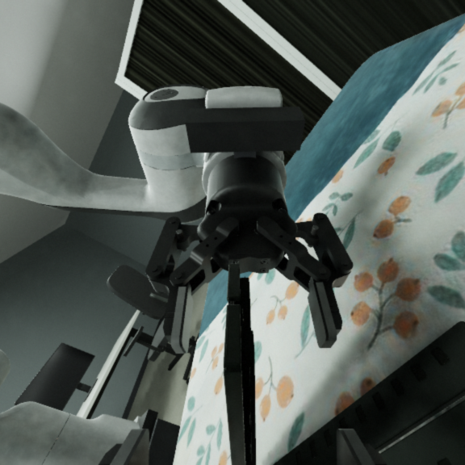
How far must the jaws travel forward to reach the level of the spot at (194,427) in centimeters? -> 26.4 centimeters
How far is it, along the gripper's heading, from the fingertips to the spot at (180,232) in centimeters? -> 7.9 centimeters
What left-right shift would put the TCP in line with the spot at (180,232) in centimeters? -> left 5.1 centimeters
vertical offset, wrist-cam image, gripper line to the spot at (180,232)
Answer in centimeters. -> up 10.2 centimeters
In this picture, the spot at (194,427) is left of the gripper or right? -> left
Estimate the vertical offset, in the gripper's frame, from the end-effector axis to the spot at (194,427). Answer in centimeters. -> down 17.9 centimeters
